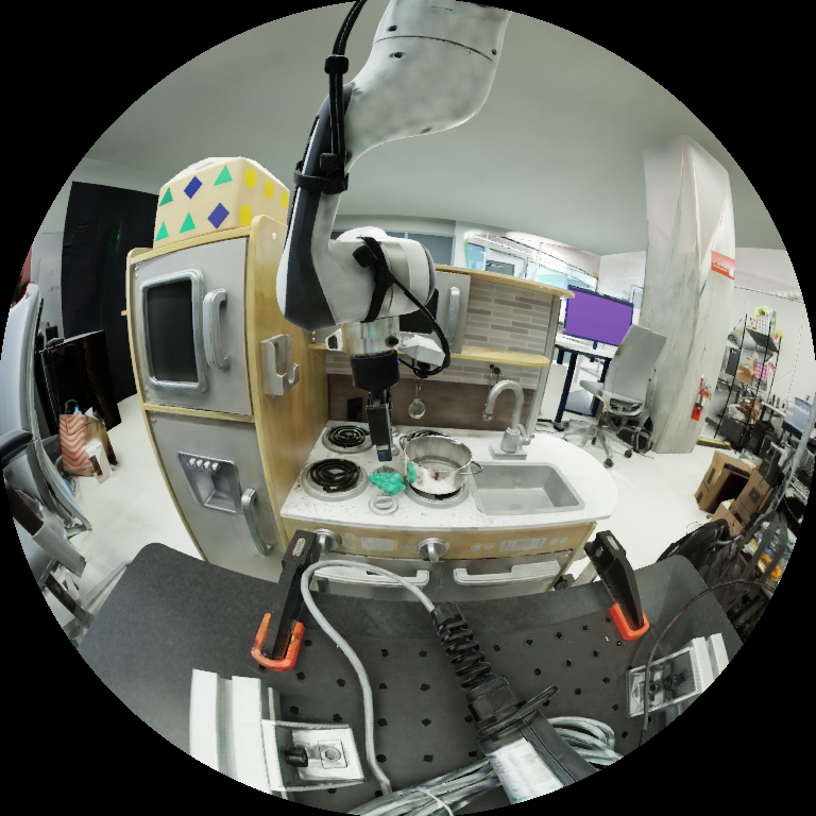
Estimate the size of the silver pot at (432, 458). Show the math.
Physical size ≈ 13.8 cm
Edges: (405, 464), (479, 464)
Size in the image = 479 - 405 = 74 px
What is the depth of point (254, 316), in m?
0.310
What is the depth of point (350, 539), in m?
0.460
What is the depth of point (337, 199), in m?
0.186
